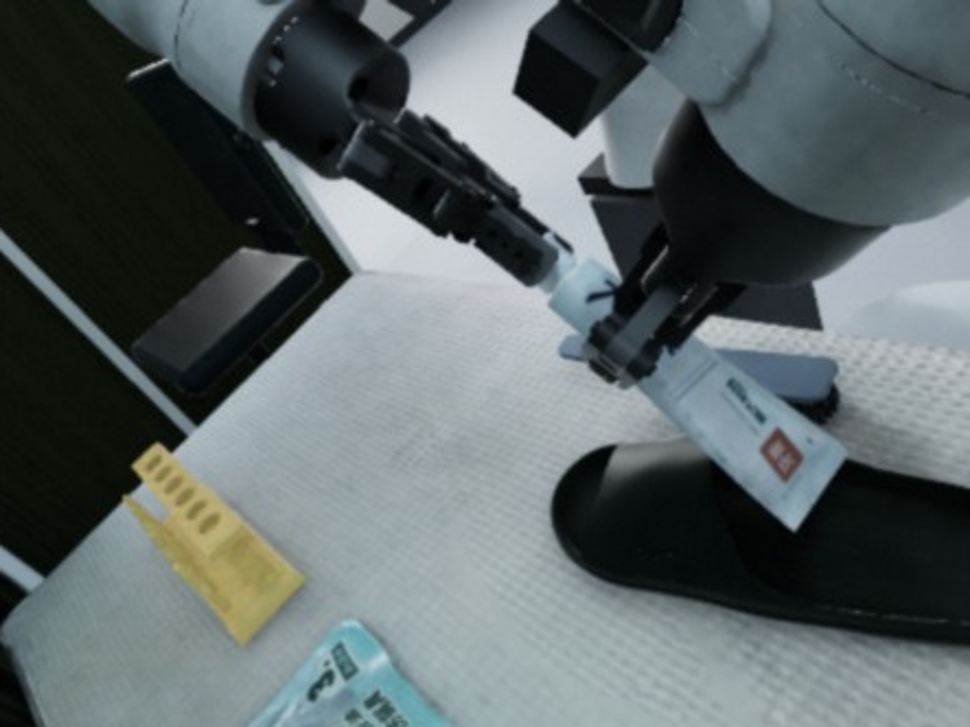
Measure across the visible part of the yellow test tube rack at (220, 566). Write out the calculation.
Actual size ≈ 6.7 cm
Opposite edges: (173, 571), (231, 509)
Size in the image = √((231 - 173)² + (571 - 509)²) = 85 px
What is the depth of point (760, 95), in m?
0.177
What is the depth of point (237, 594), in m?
0.638
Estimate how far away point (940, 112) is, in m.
0.154
